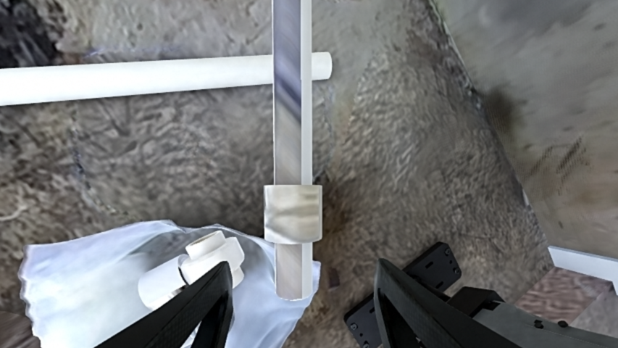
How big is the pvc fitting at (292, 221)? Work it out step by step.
Real size ≈ 3.6 cm
Endpoints: (292, 184), (292, 244)
Apparent size = 244 - 184 = 60 px
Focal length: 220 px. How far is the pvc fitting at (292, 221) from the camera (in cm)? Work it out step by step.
Distance = focal length · real size / apparent size = 220 · 3.6 / 60 = 13.2 cm
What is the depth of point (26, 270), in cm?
17.4
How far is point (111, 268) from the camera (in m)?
0.209
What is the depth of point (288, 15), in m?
0.131
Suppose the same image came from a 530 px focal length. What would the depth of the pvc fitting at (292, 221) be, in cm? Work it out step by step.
Distance = focal length · real size / apparent size = 530 · 3.6 / 60 = 31.8 cm
